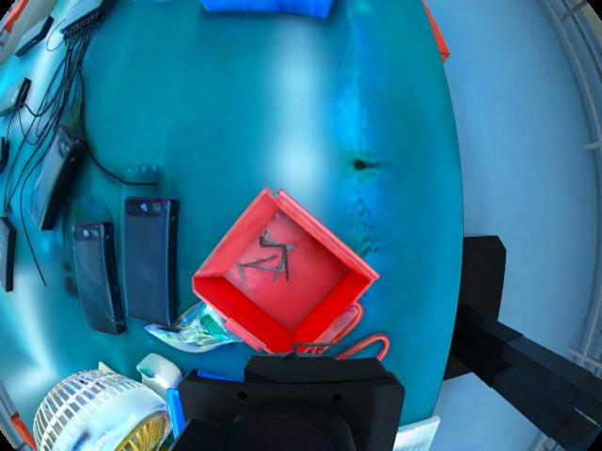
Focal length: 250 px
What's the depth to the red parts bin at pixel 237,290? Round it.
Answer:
about 26 cm
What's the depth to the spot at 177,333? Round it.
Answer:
about 26 cm
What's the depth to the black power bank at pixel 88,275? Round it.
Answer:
about 25 cm
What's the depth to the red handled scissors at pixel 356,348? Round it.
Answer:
about 27 cm
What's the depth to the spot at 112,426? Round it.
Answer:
about 14 cm
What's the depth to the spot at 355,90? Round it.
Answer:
about 27 cm
